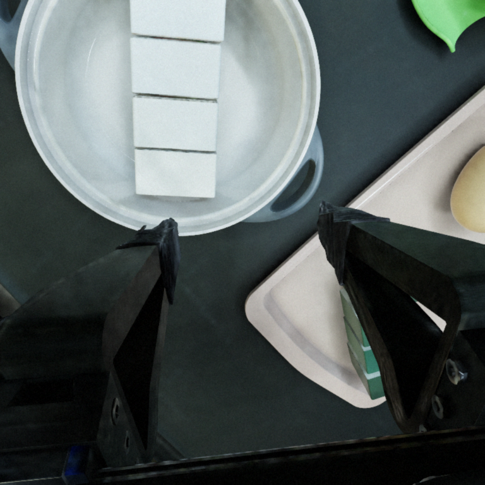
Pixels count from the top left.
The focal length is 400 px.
<question>Is the white segmented block at (167, 76) positioned less than 100 millimeters from the arm's fingertips?</question>
<answer>Yes.</answer>
<question>Which way is the spot at (24, 58) from the fingertips, left or right, and how far? Answer in a sentence.</question>
<answer>Compared with the fingertips, the spot at (24, 58) sits off to the side by 79 millimeters to the left.</answer>
<question>How far does the arm still need to advance before the fingertips are even with the spot at (24, 58)? Answer in a sentence.</question>
<answer>Projected onto the approach axis, the distance from the fingertips to the spot at (24, 58) comes to 44 millimeters.</answer>
